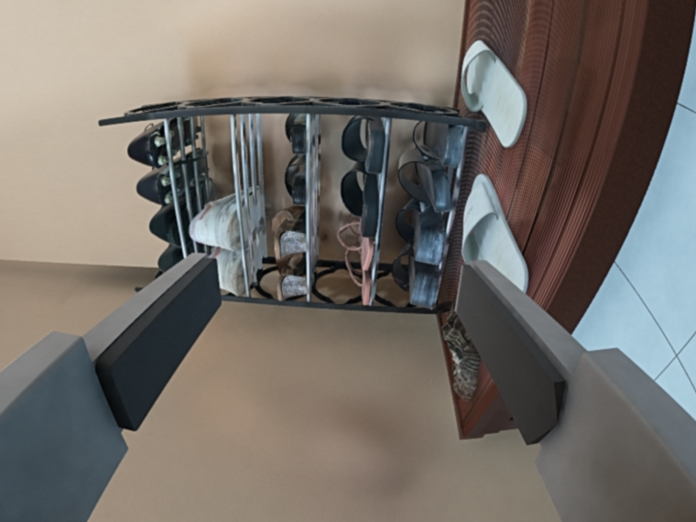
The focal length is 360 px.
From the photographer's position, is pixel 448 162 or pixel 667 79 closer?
pixel 667 79

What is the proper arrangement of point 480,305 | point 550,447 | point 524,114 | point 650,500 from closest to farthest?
point 650,500 → point 550,447 → point 480,305 → point 524,114

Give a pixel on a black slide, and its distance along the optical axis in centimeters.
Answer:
[362, 205], 80.7 centimeters

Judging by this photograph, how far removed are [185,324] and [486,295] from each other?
0.189 feet

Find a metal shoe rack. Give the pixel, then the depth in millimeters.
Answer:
(478, 125), 578 millimeters

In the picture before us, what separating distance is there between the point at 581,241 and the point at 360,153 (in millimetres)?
547

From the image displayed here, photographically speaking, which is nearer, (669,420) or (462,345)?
(669,420)

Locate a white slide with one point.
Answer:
[505,97]

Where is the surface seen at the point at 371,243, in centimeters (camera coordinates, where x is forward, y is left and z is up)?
(70.3, -4.6, 3.5)

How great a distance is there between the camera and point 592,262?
13.70 inches

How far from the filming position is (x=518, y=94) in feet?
1.429

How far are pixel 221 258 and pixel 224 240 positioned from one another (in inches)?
3.48

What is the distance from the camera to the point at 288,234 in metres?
0.719

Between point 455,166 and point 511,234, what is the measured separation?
18.9cm

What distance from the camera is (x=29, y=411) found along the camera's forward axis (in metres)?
0.025

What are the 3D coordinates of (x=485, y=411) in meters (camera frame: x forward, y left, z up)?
(0.560, -0.245, -0.268)

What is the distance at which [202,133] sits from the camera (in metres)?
0.774

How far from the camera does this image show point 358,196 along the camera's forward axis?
2.730ft

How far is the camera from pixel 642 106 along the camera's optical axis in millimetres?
229

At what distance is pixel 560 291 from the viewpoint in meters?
0.374
